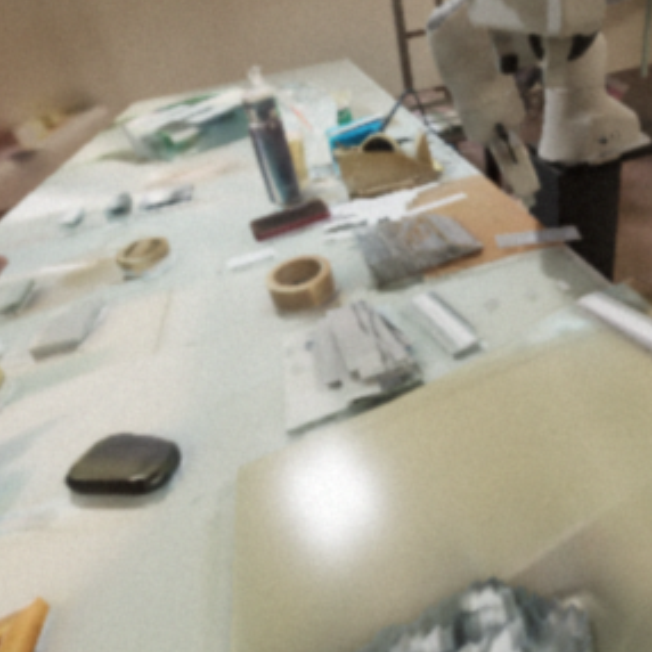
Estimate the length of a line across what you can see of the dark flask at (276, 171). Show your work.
Real size ≈ 17.0 cm
Endpoints: (264, 125), (285, 202)
Apparent size = sqrt((285 - 264)^2 + (202 - 125)^2) = 80 px
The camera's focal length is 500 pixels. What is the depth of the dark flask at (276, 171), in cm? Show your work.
Distance from the camera = focal length * real size / apparent size = 500 * 17.0 / 80 = 106.2 cm
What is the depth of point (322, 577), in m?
0.387
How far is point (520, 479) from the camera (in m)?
0.431
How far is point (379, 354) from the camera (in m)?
0.582
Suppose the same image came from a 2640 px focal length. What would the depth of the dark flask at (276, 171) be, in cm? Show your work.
Distance from the camera = focal length * real size / apparent size = 2640 * 17.0 / 80 = 561.0 cm
